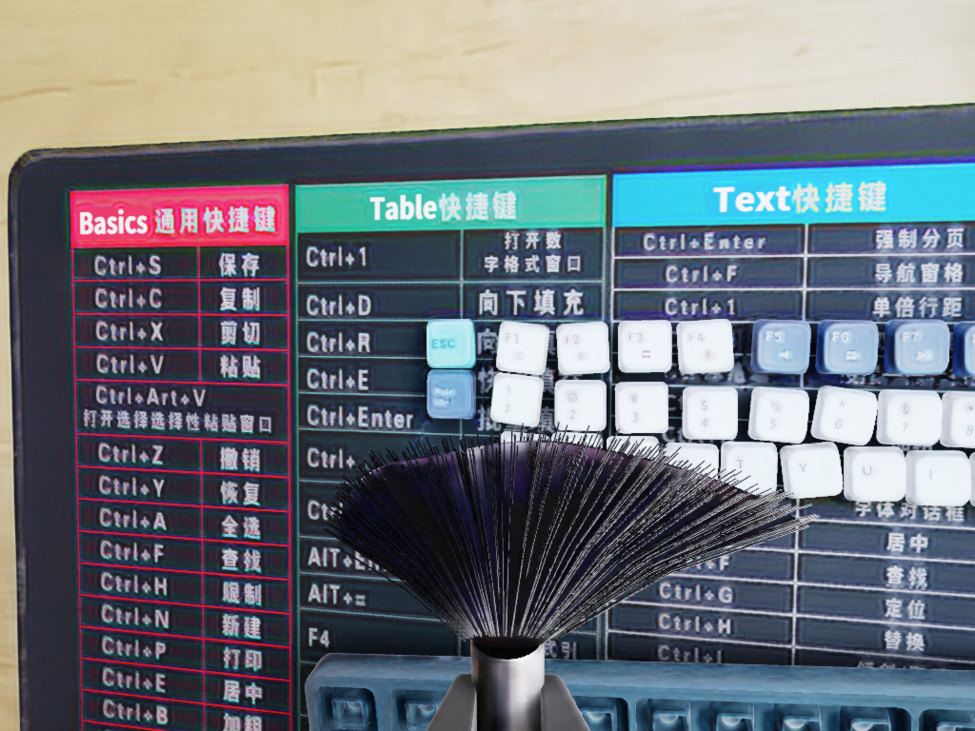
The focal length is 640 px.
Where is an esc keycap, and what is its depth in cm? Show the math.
Pixel: (447, 338)
Edge pixels: (426, 343), (475, 343)
Apparent size = 475 - 426 = 49 px
Physical size ≈ 1.7 cm
Depth = focal length * physical size / apparent size = 640 * 1.7 / 49 = 22.2 cm
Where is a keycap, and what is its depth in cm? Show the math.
Pixel: (854, 421)
Edge pixels: (840, 442), (849, 389)
Apparent size = sqrt((849 - 840)^2 + (442 - 389)^2) = 54 px
Physical size ≈ 1.7 cm
Depth = focal length * physical size / apparent size = 640 * 1.7 / 54 = 20.1 cm
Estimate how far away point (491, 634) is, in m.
0.088
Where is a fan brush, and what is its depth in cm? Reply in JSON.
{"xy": [479, 552], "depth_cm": 8.5}
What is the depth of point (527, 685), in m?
0.089
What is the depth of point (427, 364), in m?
0.234
